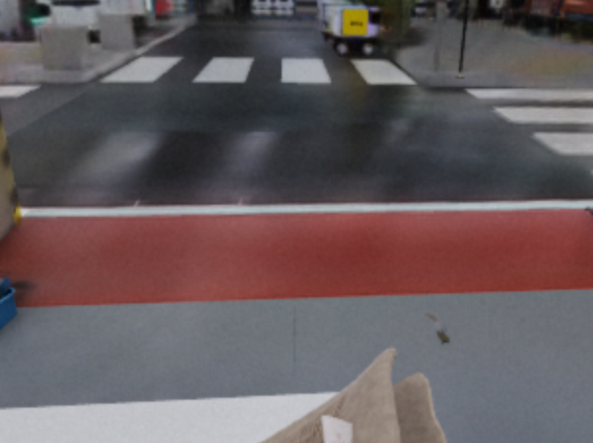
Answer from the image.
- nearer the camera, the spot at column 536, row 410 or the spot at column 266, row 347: spot at column 536, row 410
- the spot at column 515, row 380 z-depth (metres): 1.7
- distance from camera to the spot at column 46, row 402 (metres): 1.7
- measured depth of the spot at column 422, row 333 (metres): 1.9
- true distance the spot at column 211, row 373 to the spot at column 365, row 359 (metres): 0.5
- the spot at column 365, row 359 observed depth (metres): 1.8
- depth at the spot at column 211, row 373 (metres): 1.8
